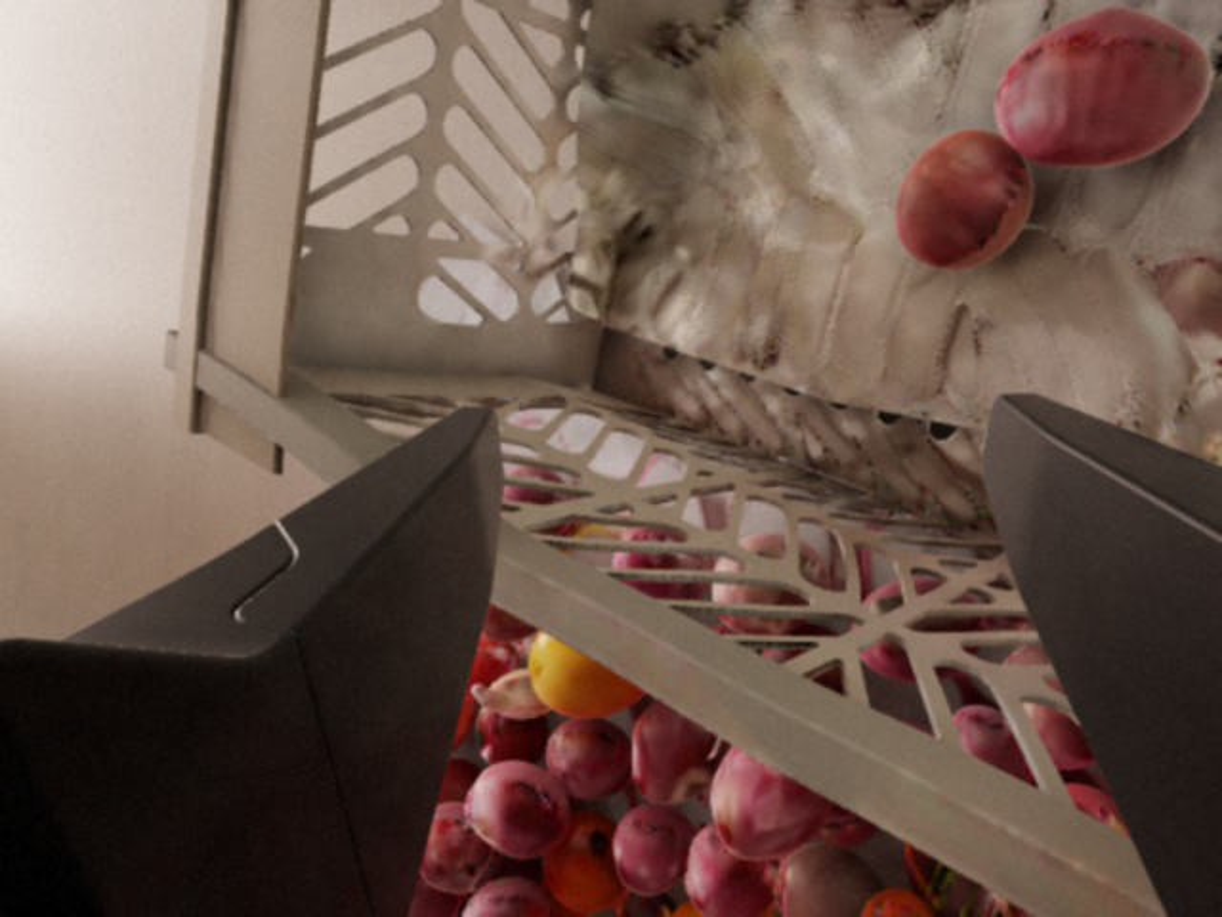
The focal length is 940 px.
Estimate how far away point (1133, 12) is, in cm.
26.1
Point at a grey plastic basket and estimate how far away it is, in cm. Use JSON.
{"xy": [331, 335], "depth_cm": 32.2}
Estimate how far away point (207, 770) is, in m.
0.050
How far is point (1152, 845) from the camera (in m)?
0.079
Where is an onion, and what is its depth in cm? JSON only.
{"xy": [967, 214], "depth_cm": 28.9}
